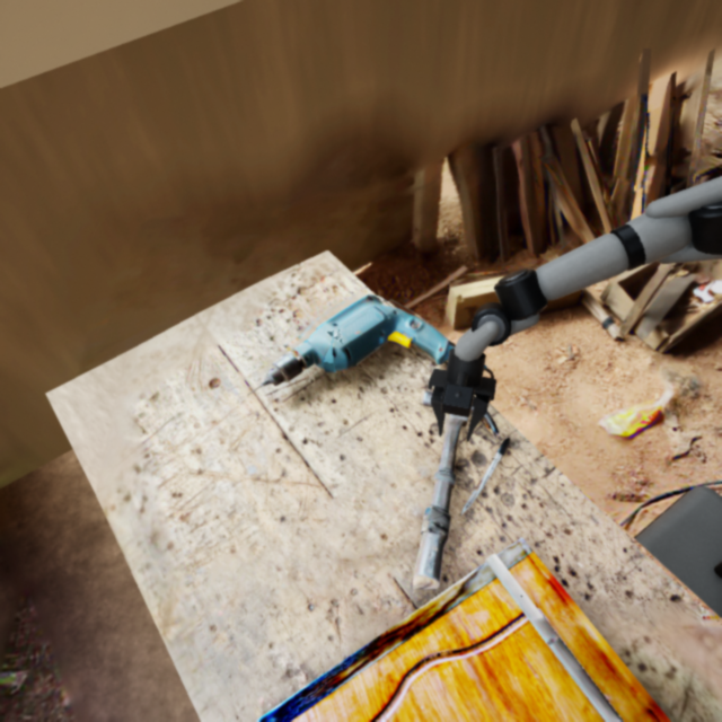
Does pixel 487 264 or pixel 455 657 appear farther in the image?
pixel 487 264

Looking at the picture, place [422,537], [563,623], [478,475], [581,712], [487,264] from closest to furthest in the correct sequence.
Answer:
[581,712] < [563,623] < [422,537] < [478,475] < [487,264]

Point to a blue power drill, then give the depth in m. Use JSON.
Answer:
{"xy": [373, 328], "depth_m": 1.073}

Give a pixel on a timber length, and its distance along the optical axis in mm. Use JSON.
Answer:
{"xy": [601, 209], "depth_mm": 2201}

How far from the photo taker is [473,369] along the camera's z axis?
0.892 metres

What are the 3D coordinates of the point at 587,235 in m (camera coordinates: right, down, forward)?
(0.849, -0.472, 2.203)

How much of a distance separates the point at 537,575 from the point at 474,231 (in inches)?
63.64

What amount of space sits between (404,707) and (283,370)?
0.551m

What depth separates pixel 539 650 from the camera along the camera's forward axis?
0.770 m

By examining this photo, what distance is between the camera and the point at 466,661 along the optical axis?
768 mm

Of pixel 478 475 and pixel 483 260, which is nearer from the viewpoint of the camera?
pixel 478 475

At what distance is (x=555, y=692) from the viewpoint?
0.741m

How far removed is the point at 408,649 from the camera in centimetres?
78.2

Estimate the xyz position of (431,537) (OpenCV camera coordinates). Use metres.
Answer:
(0.104, 0.259, 0.862)

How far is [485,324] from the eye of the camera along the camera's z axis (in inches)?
33.67

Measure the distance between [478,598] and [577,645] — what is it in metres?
0.135

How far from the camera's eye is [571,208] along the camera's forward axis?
7.386 ft

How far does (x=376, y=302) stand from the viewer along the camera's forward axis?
1106 millimetres

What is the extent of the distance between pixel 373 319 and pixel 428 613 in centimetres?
50.9
